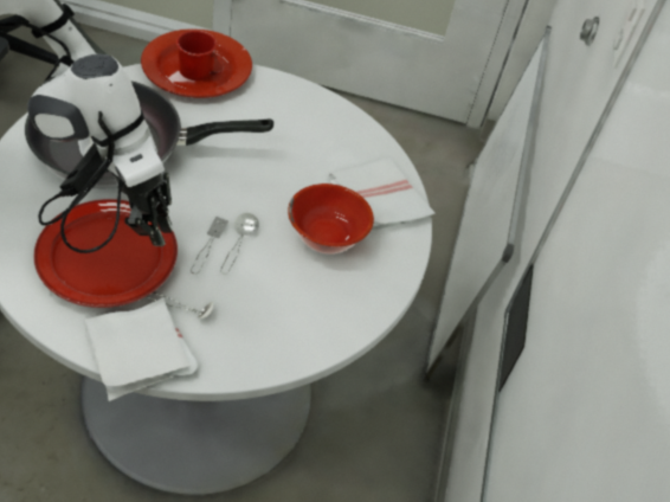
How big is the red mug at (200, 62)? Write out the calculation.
True size ≈ 11.5 cm
Edge pixels: (198, 30), (202, 80)
Size in the image = √((202 - 198)² + (80 - 30)²) = 50 px
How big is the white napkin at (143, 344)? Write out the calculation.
True size ≈ 15.2 cm
Edge pixels: (93, 361), (180, 332)
Size in the image = √((180 - 93)² + (361 - 332)²) = 92 px
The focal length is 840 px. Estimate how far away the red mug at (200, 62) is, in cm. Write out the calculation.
Depth = focal length · true size / size in the image = 840 · 11.5 / 50 = 193.2 cm
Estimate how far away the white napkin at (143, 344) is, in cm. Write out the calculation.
Depth = focal length · true size / size in the image = 840 · 15.2 / 92 = 138.8 cm
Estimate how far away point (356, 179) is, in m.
1.75
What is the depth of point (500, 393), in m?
1.63
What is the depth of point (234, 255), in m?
1.59
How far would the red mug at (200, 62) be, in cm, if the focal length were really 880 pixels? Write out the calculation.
Depth = focal length · true size / size in the image = 880 · 11.5 / 50 = 202.4 cm
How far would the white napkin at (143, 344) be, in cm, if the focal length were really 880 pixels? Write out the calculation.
Depth = focal length · true size / size in the image = 880 · 15.2 / 92 = 145.4 cm
